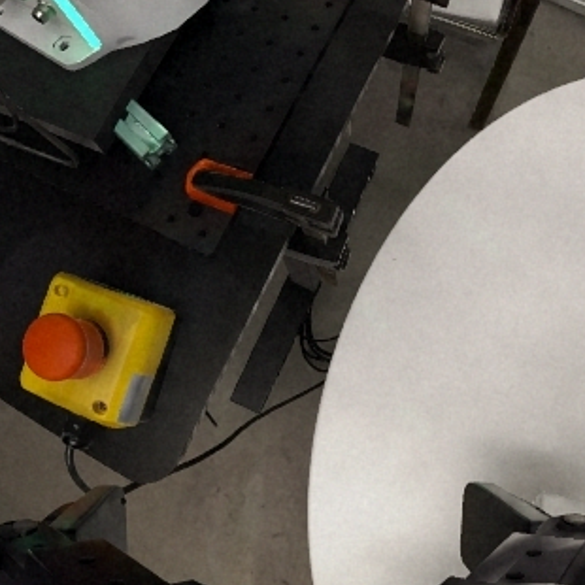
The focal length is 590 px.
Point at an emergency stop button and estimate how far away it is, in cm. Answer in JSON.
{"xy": [51, 340], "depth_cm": 29.5}
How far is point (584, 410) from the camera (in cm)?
48.9
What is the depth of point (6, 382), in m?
0.403
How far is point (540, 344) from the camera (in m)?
0.505
